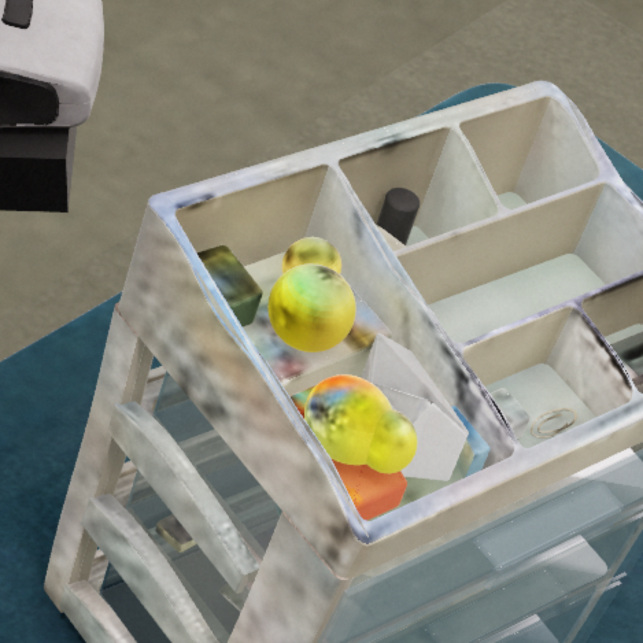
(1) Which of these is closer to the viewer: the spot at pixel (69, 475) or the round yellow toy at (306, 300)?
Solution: The round yellow toy at (306, 300).
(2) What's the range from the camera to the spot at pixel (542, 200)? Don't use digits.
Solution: Ninety-nine centimetres.
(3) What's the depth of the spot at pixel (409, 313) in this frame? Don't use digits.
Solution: Ninety-four centimetres.
